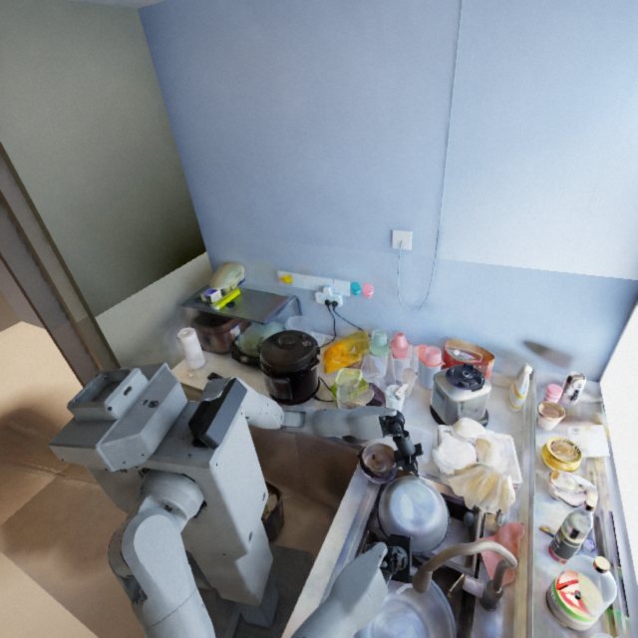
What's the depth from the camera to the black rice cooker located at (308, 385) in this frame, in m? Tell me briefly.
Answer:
Around 1.70 m.
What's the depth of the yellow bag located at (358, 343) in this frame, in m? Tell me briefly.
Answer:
Around 1.90 m.
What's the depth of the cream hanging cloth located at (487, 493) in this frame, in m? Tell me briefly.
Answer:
Around 1.16 m.
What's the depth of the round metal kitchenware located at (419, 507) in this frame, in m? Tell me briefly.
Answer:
Around 1.15 m.
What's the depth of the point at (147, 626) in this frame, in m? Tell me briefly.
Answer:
Around 0.70 m.
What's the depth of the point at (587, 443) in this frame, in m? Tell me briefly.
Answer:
Around 1.27 m.
